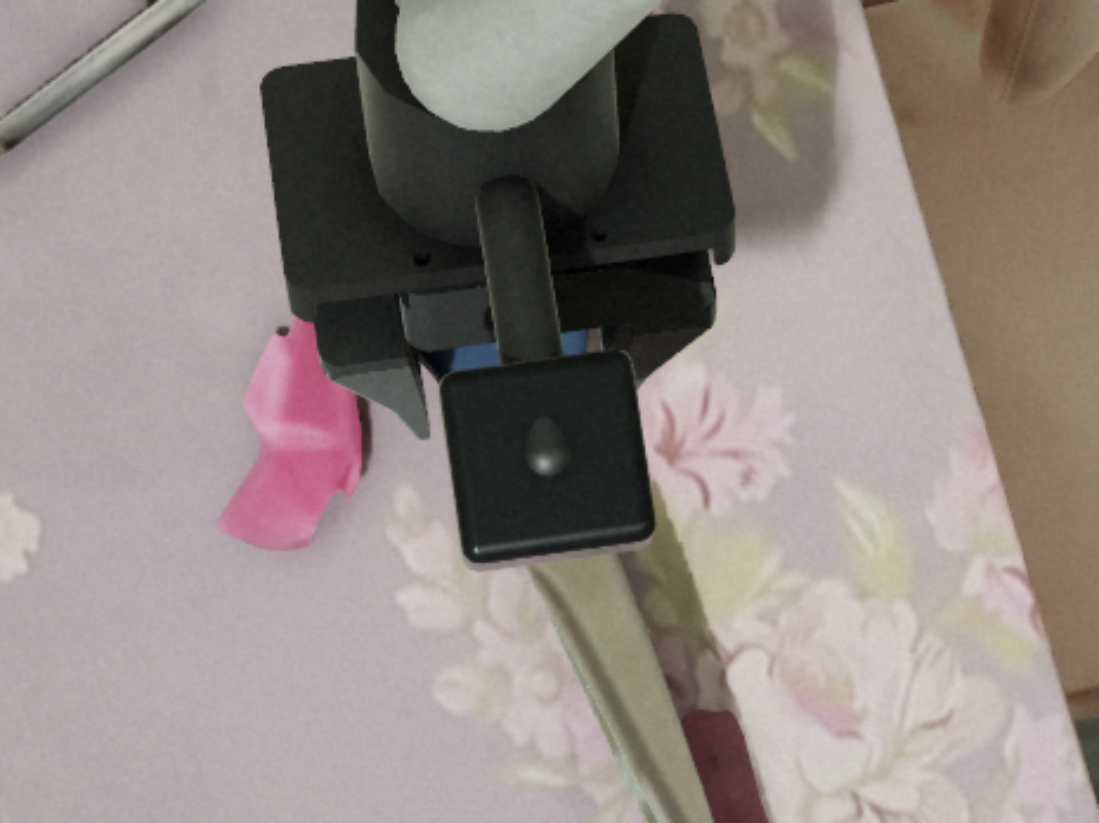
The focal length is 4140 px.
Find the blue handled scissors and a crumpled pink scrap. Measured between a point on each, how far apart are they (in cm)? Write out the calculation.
Blue handled scissors: pixel (610, 613), depth ≈ 100.5 cm
Crumpled pink scrap: pixel (310, 433), depth ≈ 104.9 cm
Offset across the image ≈ 8.7 cm
Depth offset = 104.9 − 100.5 = 4.4 cm
Total distance = √(offset across the image² + depth offset²) = √(8.7² + 4.4²) = 9.7 cm
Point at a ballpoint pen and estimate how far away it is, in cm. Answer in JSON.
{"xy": [173, 13], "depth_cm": 107.6}
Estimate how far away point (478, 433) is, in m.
0.88
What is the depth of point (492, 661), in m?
1.04
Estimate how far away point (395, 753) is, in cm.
103.4
